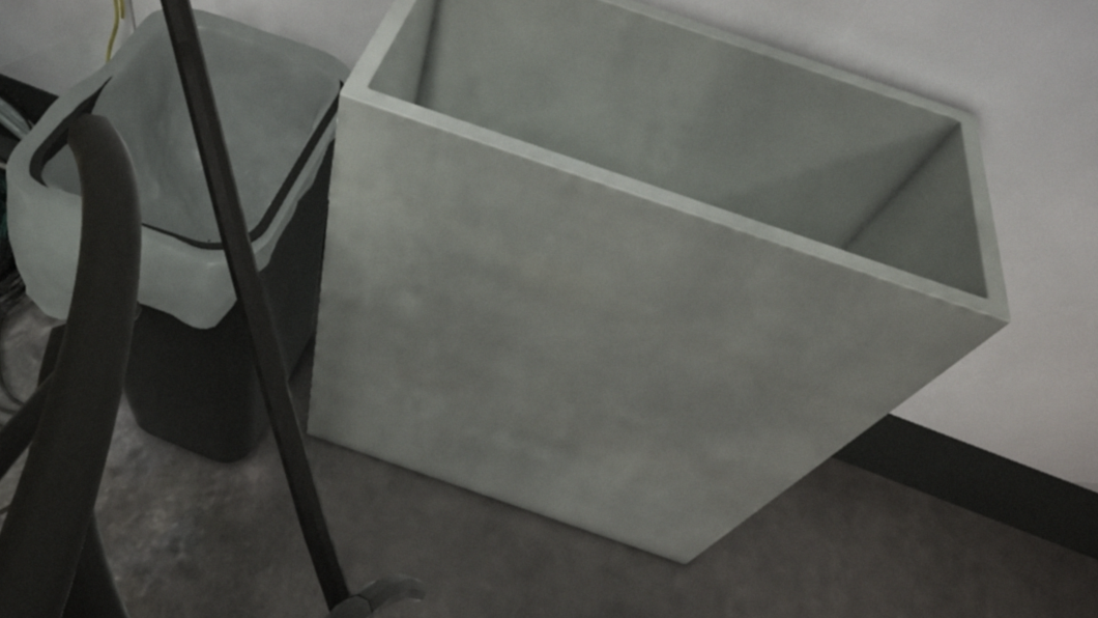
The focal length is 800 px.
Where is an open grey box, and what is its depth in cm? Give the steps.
Pixel: (548, 261)
Endpoints: (331, 172), (938, 375)
Apparent size = √((938 - 331)² + (375 - 172)²) = 640 px
Actual size ≈ 62.2 cm
Distance from the camera = focal length × actual size / apparent size = 800 × 62.2 / 640 = 77.8 cm
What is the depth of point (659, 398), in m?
0.924
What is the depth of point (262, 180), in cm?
101.0
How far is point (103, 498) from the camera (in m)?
1.142
